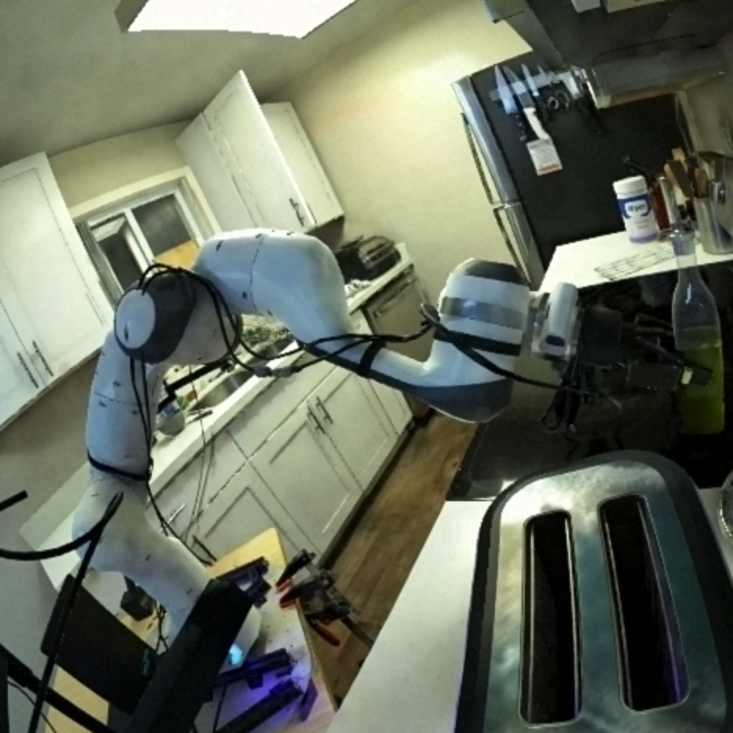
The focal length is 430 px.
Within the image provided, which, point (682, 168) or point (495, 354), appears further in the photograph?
point (682, 168)

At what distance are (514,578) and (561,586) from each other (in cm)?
9.6

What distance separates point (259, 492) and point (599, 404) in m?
1.387

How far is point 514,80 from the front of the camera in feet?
4.213

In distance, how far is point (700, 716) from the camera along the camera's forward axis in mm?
85

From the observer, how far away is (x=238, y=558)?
980mm

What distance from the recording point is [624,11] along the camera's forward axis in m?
0.349

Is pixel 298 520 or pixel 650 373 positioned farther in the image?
pixel 298 520

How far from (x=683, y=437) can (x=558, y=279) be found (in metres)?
0.826

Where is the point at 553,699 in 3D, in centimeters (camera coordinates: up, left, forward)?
(-20.9, -11.1, 19.0)

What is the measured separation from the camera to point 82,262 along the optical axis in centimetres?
146.9

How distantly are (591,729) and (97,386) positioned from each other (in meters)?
0.639

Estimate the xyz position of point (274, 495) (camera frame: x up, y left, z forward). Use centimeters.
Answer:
(-52.7, 39.0, 169.0)

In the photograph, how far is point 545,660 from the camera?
0.641 ft

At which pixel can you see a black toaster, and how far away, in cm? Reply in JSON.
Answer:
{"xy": [619, 677], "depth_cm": 12.2}

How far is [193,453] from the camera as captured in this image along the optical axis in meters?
1.420

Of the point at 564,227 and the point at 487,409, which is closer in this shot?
the point at 487,409

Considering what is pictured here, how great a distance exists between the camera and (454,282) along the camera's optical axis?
43.9 centimetres

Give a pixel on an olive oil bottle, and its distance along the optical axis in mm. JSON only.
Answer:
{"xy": [699, 351], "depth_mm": 373}
